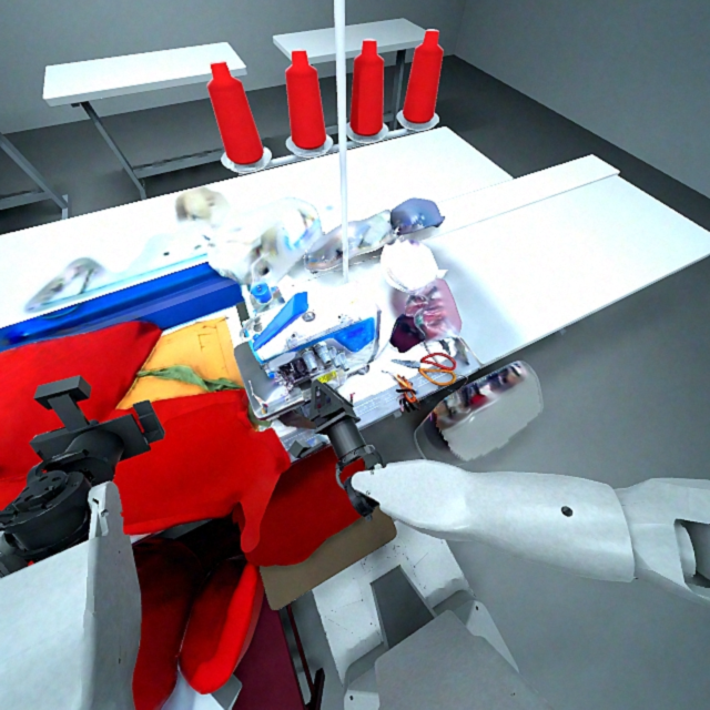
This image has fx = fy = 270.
Report the depth value at the thread cone located at (x=298, y=99). (in centimeters)
Answer:
~47.3 centimeters
What distance separates the spot at (x=39, y=665) from the yellow cardboard sheet located at (x=212, y=352) (centimeters)?
Answer:
~67.1 centimeters
From the camera, how far is the yellow cardboard sheet located at (x=212, y=352) (centimeters)?
Answer:
~80.0 centimeters
camera to the white bag located at (x=407, y=266) distance pls
(in centimeters)
Answer:
~76.1 centimeters
how far away is the overlock machine cloth plate located at (x=271, y=389) from the camera in this shot
(in centimeters)
Answer:
~64.9 centimeters
Need depth of the spot at (x=264, y=297) from the camera. (in centimeters)
Answer:
~58.8 centimeters
